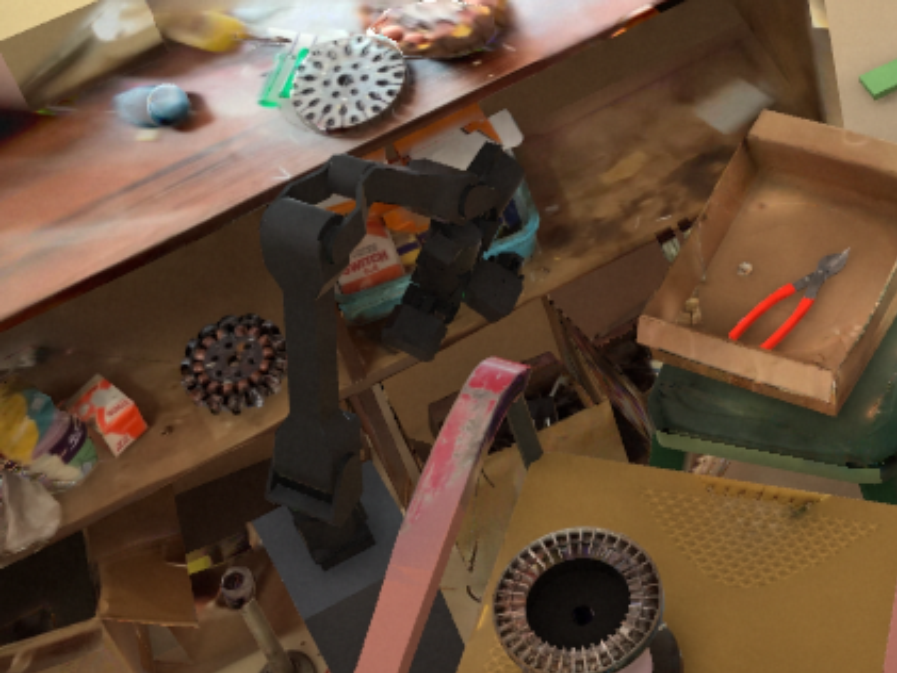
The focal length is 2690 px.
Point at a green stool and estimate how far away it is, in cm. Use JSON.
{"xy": [727, 409], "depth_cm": 276.4}
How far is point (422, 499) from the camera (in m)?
2.538
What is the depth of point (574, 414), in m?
3.080
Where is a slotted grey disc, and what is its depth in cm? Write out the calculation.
Location: (371, 73)
Opposite edges: (294, 104), (406, 66)
Size in pixels = sqrt((406 - 294)^2 + (104 - 66)^2) = 118 px
Actual size ≈ 12.1 cm
Depth = focal length * actual size / size in pixels = 2690 * 12.1 / 118 = 275.8 cm
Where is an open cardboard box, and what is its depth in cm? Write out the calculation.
Location: (883, 194)
Opposite edges: (730, 383), (873, 136)
Size in pixels = sqrt((873 - 730)^2 + (383 - 136)^2) = 285 px
Actual size ≈ 31.2 cm
Depth = focal length * actual size / size in pixels = 2690 * 31.2 / 285 = 294.5 cm
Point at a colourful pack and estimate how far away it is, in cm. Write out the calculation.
Location: (64, 448)
Opposite edges: (12, 471), (59, 410)
Size in pixels = sqrt((59 - 12)^2 + (471 - 410)^2) = 77 px
Actual size ≈ 8.2 cm
Depth = focal length * actual size / size in pixels = 2690 * 8.2 / 77 = 286.5 cm
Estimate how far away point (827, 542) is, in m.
2.639
